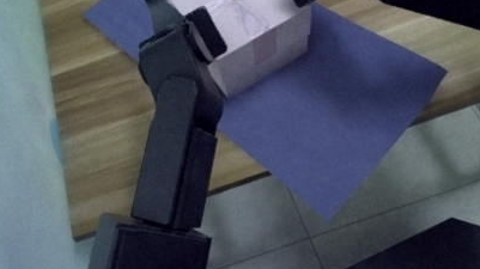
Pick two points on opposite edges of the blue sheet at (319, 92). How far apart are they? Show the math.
True size ≈ 26.3 cm
Endpoints: (259, 164), (371, 31)
Apparent size = √((371 - 259)² + (164 - 31)²) = 174 px
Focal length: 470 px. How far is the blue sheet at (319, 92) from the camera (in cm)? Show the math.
Depth = focal length × true size / apparent size = 470 × 26.3 / 174 = 71.0 cm
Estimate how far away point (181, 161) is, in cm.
45.9
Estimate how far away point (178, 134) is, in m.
0.467
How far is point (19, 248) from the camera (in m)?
0.517
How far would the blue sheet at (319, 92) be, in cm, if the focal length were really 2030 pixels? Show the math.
Depth = focal length × true size / apparent size = 2030 × 26.3 / 174 = 306.8 cm
